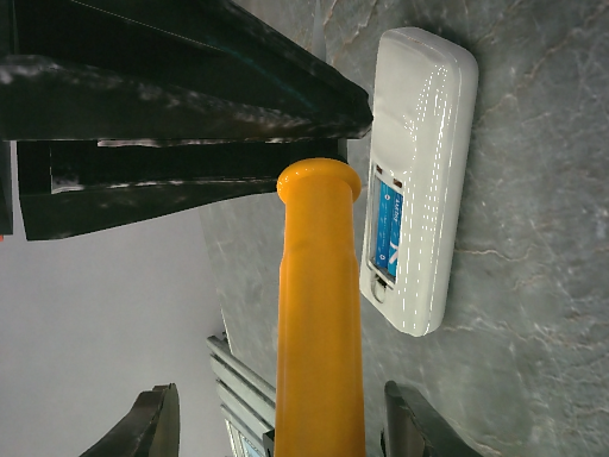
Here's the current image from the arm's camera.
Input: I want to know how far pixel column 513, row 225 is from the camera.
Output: about 0.262 m
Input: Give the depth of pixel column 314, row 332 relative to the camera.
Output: about 0.134 m
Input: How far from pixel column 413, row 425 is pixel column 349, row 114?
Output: about 0.073 m
